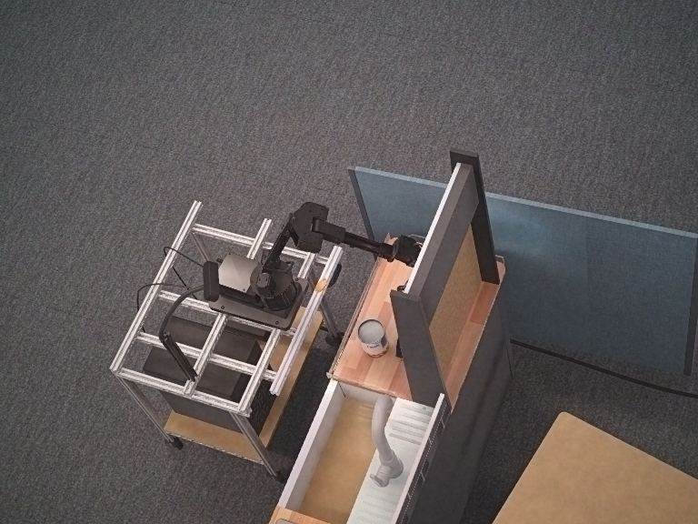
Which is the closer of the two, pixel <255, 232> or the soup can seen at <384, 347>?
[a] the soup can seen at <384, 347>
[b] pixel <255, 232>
[a]
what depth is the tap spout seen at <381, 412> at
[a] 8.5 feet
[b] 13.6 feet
[a]
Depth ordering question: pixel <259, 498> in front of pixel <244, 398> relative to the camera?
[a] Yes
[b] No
[b]
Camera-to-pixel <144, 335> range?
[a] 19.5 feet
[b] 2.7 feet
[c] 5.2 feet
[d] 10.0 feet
[d]
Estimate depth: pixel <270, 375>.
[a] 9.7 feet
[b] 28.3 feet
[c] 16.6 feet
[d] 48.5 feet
[a]
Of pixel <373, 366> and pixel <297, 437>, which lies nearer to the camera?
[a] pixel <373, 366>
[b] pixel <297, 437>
[a]
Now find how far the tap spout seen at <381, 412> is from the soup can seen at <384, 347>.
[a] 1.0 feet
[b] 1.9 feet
[a]
